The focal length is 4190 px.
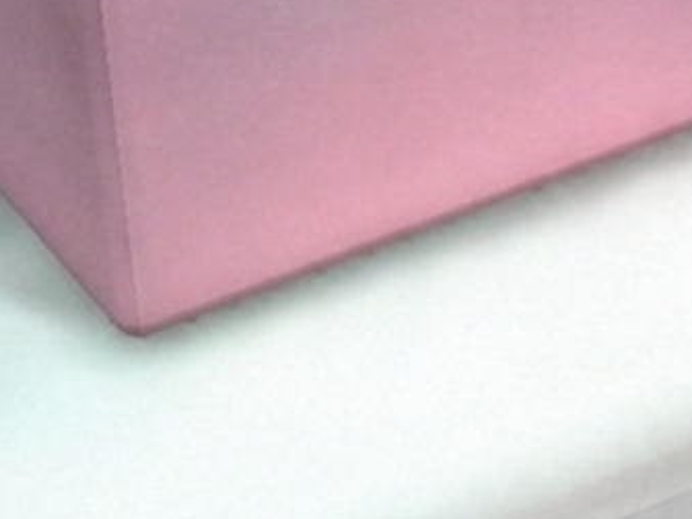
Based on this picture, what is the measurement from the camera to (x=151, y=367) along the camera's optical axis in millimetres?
384

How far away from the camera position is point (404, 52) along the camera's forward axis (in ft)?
1.261

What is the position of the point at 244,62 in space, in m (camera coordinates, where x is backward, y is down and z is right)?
(-0.376, -0.018, -0.009)

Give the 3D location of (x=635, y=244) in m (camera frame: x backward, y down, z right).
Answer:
(-0.394, -0.001, 0.027)

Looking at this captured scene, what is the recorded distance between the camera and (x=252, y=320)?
0.389 meters

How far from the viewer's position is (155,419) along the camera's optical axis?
1.239 feet

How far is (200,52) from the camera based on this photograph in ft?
1.223

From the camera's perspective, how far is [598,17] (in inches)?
15.51

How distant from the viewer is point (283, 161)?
0.384m

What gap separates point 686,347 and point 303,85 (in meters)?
0.042

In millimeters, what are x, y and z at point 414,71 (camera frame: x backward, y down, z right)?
(-386, -17, 6)

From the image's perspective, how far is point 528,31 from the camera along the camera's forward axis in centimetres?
39.1

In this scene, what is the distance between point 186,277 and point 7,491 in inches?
1.11

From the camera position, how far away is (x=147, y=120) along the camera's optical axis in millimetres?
374

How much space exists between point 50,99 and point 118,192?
1.2cm
